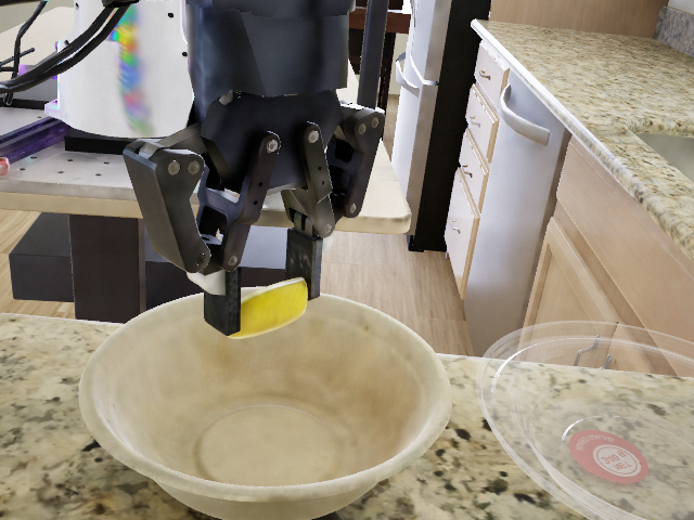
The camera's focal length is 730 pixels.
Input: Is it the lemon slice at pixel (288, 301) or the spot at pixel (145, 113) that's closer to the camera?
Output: The lemon slice at pixel (288, 301)
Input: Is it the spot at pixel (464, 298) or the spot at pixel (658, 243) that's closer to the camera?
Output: The spot at pixel (658, 243)
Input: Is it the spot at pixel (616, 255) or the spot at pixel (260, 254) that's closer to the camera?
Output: The spot at pixel (616, 255)
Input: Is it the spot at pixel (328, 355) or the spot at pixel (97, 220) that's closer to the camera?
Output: The spot at pixel (328, 355)
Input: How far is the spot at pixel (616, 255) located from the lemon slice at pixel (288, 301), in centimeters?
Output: About 87.7 cm
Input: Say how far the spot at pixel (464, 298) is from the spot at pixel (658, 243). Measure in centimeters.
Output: About 132.5 cm
